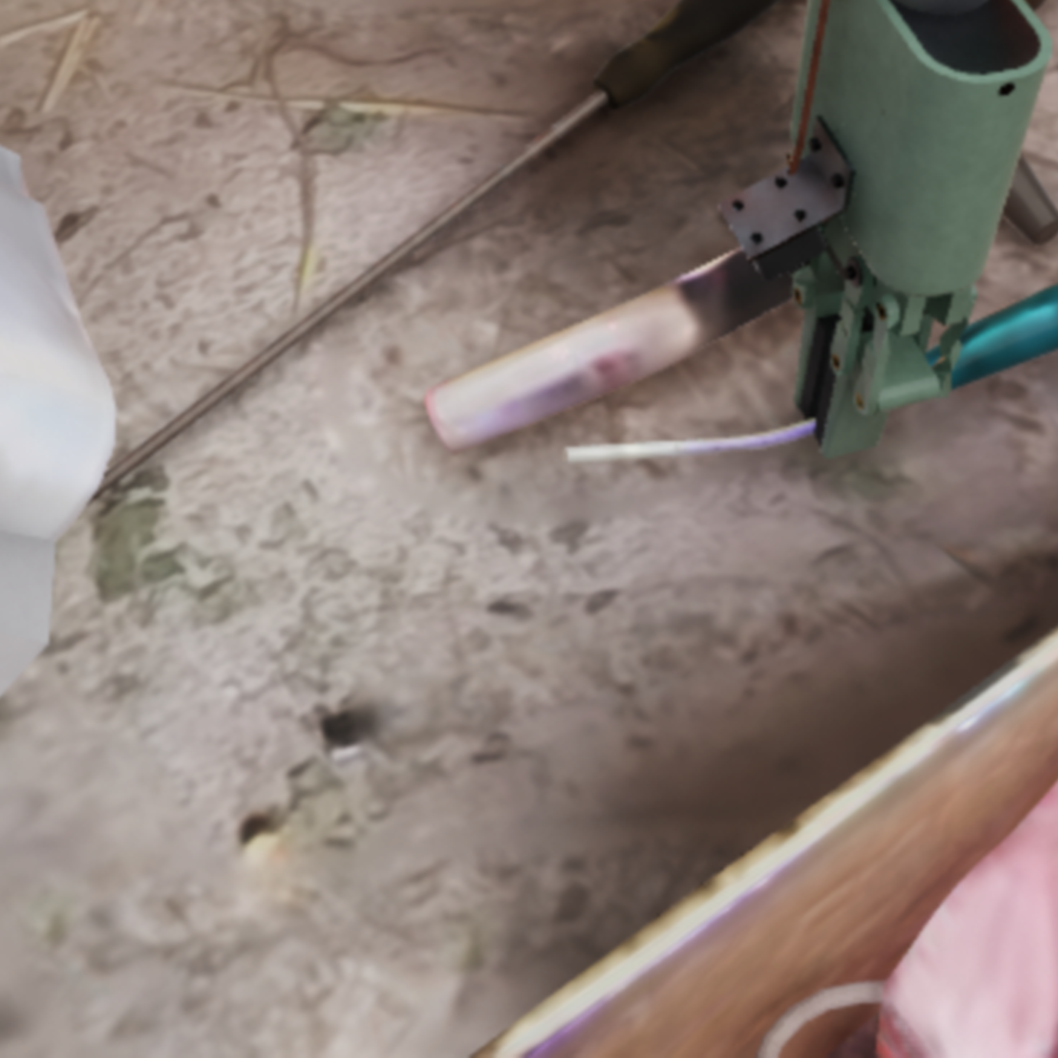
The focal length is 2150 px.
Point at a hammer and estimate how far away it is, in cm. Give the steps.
Location: (549, 364)
Edges: (596, 317), (627, 385)
Span in the image = √((627 − 596)² + (385 − 317)²) = 75 px
Actual span ≈ 2.9 cm
Distance = focal length × actual span / span in the image = 2150 × 2.9 / 75 = 83.1 cm
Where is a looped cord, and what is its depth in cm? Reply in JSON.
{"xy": [782, 1027], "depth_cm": 54.0}
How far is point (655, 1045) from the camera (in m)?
0.52
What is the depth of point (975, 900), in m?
0.55
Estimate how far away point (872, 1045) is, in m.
0.60
